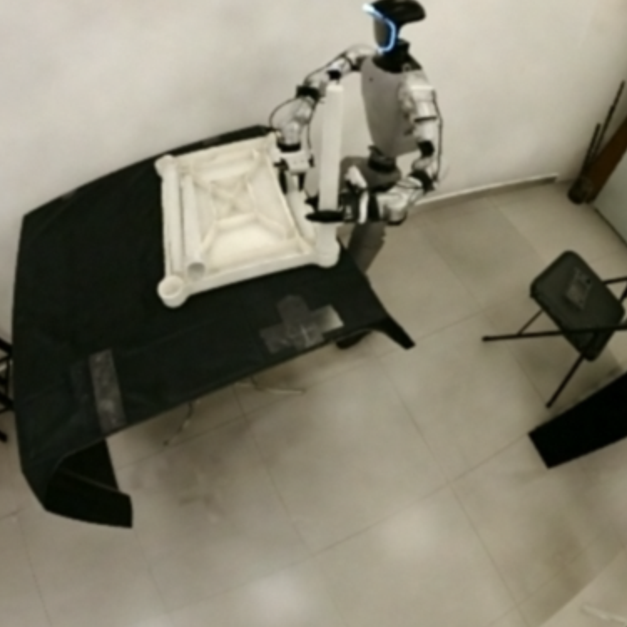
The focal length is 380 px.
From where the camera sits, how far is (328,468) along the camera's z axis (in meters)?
1.36

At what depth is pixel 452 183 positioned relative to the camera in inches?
78.85

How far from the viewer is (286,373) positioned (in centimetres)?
157.6

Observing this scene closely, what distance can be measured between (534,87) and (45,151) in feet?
7.11

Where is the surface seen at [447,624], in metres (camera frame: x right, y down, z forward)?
(0.470, 1.130, 1.009)

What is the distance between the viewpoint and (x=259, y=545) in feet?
3.95

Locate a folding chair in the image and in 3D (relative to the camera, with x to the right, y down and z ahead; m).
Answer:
[594, 338], at (0.978, 0.062, 1.088)

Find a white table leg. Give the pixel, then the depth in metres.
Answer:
(326, 164), 0.673 metres

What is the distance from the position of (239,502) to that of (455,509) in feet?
2.71

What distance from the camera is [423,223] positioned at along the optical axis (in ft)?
6.75

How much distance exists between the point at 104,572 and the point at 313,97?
69.48 inches

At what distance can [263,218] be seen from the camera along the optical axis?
956 mm

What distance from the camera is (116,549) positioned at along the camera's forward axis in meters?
1.18

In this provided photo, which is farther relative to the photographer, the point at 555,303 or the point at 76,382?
the point at 555,303

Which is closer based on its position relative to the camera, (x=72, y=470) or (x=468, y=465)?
(x=72, y=470)

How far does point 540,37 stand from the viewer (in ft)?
4.17

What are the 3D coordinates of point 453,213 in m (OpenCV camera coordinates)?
(0.812, -0.609, 2.113)

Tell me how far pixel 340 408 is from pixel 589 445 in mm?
979

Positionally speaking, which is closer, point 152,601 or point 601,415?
point 601,415
